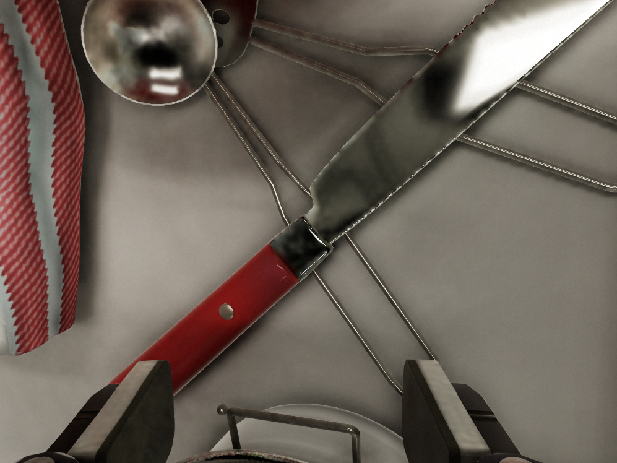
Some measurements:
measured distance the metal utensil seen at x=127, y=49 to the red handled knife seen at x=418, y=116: 0.078 m
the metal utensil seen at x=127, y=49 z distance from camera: 0.139 m
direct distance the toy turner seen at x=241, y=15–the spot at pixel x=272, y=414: 0.099 m
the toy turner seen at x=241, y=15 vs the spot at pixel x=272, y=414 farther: The toy turner seen at x=241, y=15
